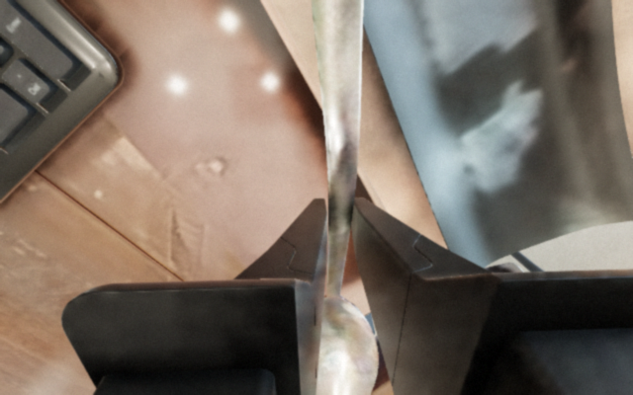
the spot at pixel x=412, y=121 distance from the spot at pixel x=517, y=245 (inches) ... 4
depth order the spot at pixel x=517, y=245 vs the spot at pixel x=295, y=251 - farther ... spot at pixel x=517, y=245
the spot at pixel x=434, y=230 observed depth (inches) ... 8
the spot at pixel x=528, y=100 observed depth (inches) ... 7
